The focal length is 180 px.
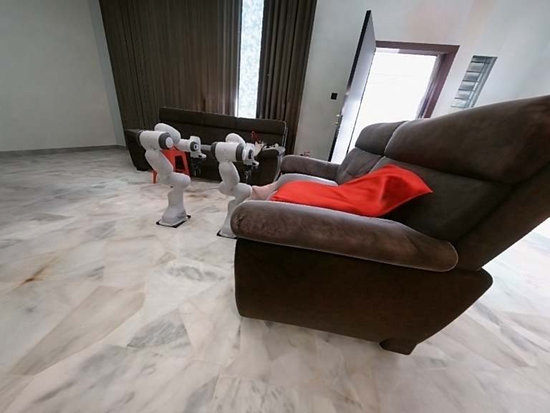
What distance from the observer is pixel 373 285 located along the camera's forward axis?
0.555m

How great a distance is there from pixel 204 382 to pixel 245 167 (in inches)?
53.95

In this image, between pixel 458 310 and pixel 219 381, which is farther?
pixel 219 381

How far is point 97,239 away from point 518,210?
1913mm

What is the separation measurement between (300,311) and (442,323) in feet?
1.491

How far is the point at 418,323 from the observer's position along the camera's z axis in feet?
1.969

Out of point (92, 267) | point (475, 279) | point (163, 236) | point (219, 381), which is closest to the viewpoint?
point (475, 279)

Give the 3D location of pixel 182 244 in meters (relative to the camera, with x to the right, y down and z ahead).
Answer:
(-0.642, 0.260, 1.251)

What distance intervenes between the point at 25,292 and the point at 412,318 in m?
1.578

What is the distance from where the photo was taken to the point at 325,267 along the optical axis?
0.553 m

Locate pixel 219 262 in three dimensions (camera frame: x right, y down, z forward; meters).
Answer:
(-0.348, 0.348, 1.134)

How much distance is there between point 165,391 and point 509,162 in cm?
113.9

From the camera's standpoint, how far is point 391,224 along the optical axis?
58.3 cm

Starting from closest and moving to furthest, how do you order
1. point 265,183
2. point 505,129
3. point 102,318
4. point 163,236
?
1. point 505,129
2. point 102,318
3. point 163,236
4. point 265,183

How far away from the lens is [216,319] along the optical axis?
801 mm

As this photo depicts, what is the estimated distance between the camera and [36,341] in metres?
0.649

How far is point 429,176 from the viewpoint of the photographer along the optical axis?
2.034 feet

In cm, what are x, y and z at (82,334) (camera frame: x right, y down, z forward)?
(-73.0, 48.5, 68.7)

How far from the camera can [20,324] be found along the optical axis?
0.692 m

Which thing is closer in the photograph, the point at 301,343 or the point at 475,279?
the point at 475,279

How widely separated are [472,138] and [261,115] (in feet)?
9.892

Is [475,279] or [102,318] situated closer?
[475,279]

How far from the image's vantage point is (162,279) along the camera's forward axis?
3.157 feet
